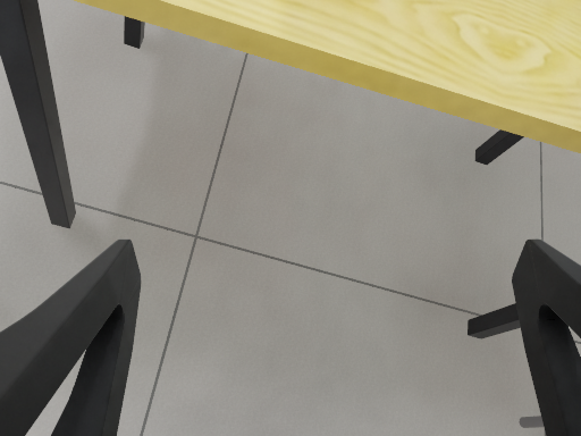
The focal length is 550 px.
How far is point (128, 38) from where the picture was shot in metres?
1.180

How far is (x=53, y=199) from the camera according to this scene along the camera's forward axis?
904mm

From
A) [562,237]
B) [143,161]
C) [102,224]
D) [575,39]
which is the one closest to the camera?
[575,39]

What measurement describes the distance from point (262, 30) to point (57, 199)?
0.649 m

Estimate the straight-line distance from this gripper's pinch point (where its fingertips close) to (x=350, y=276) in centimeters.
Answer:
103.3

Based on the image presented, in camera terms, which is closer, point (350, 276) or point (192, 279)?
point (192, 279)

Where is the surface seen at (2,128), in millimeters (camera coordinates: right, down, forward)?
(-553, -171, 1056)

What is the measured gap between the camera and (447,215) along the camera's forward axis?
1278 millimetres

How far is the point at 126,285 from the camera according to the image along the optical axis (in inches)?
4.75

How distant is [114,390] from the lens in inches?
4.49

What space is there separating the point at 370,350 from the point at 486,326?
242mm

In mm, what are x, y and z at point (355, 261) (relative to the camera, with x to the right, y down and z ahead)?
(138, 93, 1166)

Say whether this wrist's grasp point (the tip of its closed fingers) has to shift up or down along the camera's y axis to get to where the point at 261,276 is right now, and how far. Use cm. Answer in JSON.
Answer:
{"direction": "down", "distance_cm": 10.7}

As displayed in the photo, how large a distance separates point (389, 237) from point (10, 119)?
810 millimetres

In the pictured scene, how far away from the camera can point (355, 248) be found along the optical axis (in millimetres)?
1178

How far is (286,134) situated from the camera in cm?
123.4

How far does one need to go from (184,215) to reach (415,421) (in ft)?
2.001

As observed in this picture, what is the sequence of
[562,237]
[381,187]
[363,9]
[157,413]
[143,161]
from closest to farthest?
[363,9], [157,413], [143,161], [381,187], [562,237]

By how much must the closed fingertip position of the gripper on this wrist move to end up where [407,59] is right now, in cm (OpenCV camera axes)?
(7.7, -12.5, 27.3)

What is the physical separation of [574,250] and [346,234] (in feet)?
1.968

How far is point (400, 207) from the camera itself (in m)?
1.248

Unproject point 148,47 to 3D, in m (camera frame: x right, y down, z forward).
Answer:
(-0.315, -0.378, 1.216)

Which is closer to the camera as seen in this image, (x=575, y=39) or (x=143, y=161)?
(x=575, y=39)

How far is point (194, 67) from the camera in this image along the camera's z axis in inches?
48.45

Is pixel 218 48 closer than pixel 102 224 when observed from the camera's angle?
No

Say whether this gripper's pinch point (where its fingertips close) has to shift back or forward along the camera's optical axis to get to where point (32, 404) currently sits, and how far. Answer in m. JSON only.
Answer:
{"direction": "back", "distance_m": 0.048}

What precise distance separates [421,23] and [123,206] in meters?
0.785
